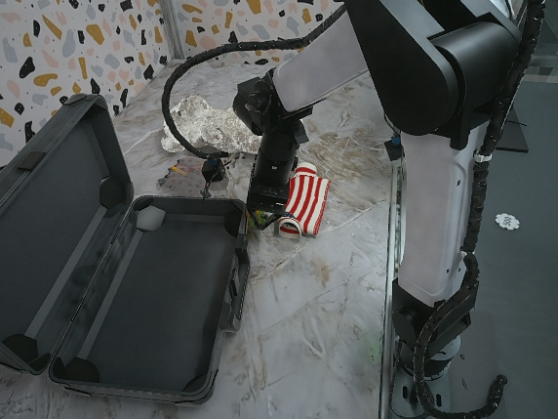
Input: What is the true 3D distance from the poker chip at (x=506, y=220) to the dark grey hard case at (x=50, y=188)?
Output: About 0.756 metres.
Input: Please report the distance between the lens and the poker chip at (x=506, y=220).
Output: Around 0.681 metres.
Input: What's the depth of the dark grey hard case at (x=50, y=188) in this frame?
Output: Somewhere near 0.499 metres.
